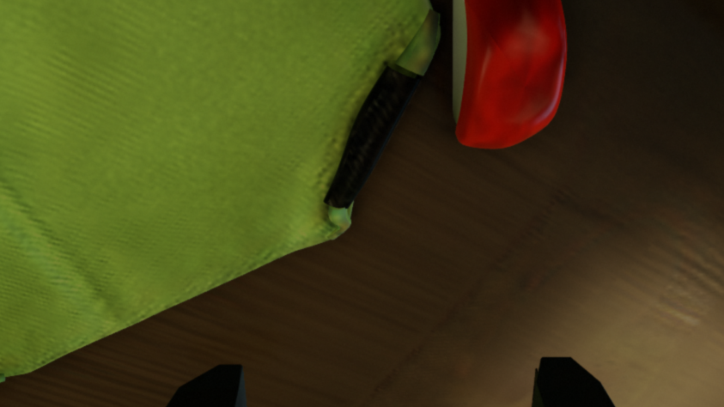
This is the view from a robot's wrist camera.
The spot at column 378, row 124 lies at roughly 0.211m from the camera.
The spot at column 172, row 341 lies at roughly 0.261m from the camera.
The spot at column 338, row 61 lies at roughly 0.209m from the camera.
The spot at column 494, row 190 lies at roughly 0.243m from the camera.
